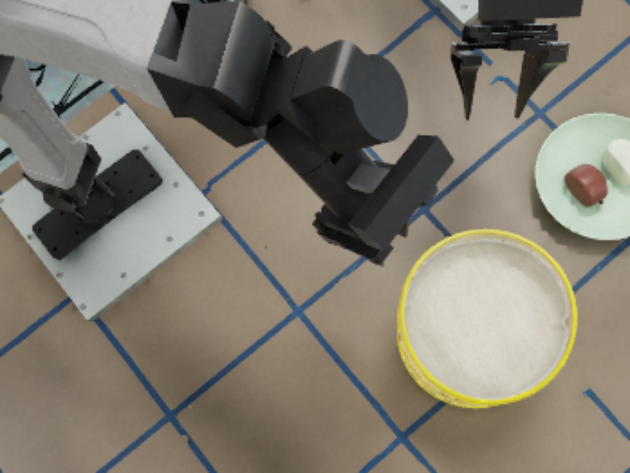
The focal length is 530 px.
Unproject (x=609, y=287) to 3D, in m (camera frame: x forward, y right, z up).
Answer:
(0.736, 0.434, -0.079)

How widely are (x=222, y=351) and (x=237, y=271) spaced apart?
0.12 m

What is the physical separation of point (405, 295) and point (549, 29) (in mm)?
315

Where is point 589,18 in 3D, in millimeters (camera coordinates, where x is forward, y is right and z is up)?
(901, 447, 334)

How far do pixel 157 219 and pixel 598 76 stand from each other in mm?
719

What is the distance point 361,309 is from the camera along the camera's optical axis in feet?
2.54

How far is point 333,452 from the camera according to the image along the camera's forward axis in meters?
0.70

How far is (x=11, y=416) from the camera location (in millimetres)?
787

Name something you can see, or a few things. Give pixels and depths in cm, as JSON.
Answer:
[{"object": "light green plate", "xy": [553, 163], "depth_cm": 81.0}]

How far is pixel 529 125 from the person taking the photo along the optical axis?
2.778 feet

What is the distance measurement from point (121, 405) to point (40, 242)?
0.917 feet

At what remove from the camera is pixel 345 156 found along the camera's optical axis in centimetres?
45.8

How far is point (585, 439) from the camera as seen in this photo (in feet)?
2.17

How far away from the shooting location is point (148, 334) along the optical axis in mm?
804

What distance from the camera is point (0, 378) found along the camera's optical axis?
811mm
